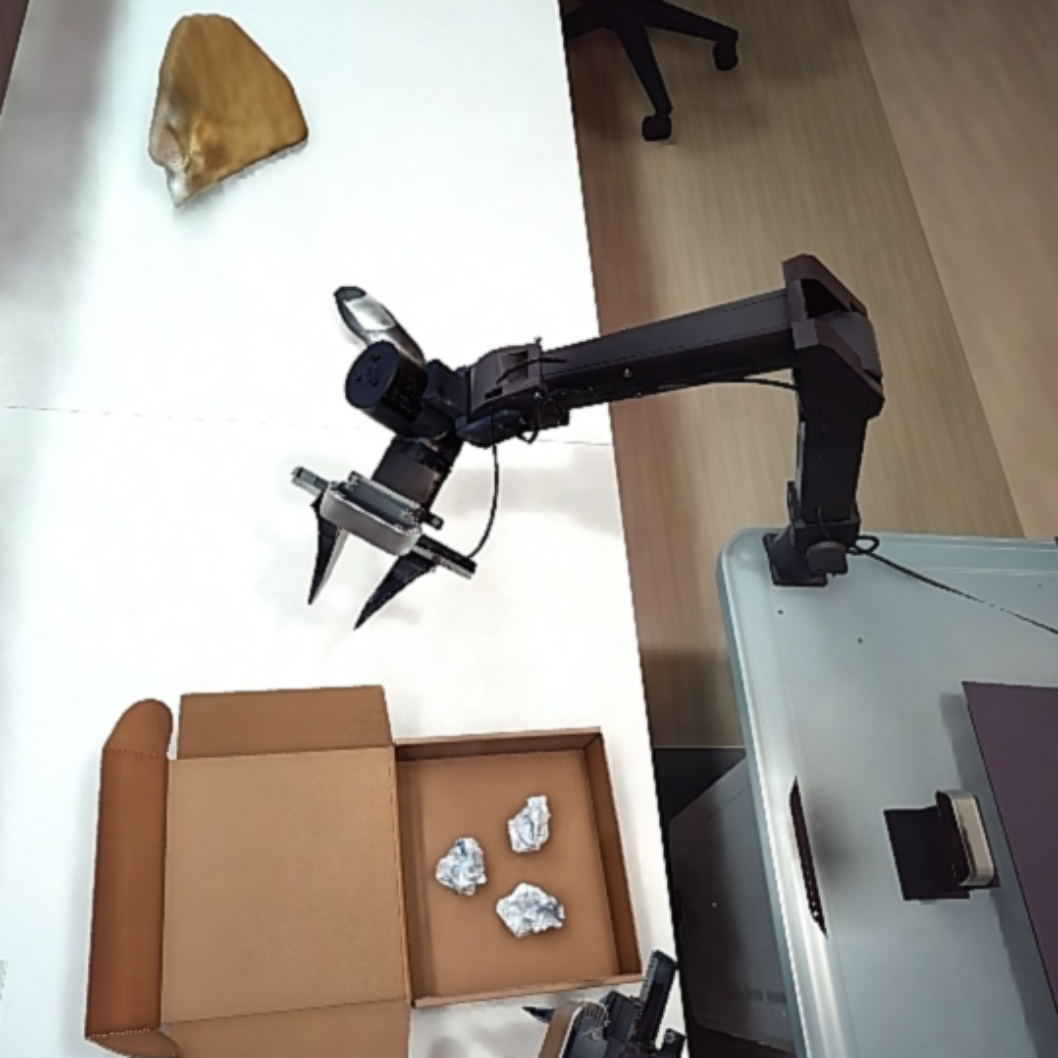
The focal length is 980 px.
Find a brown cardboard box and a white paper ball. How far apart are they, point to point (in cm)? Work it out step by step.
Brown cardboard box: pixel (224, 864), depth: about 76.5 cm
White paper ball: pixel (458, 872), depth: about 83.0 cm
Gap across the image: about 18.4 cm
Depth gap = 83.0 - 76.5 = 6.5 cm
Distance = sqrt(gap across the image^2 + depth gap^2) = sqrt(18.4^2 + 6.5^2) = 19.5 cm
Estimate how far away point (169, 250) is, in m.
1.104
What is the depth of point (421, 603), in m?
0.961
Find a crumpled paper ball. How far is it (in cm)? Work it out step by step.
Pixel: (525, 913)
Edge pixels: (512, 931), (548, 895)
Apparent size = sqrt((548 - 512)^2 + (931 - 895)^2) = 51 px
Physical size: about 4.2 cm
Depth = focal length * physical size / apparent size = 980 * 4.2 / 51 = 80.7 cm
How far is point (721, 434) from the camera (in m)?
2.061
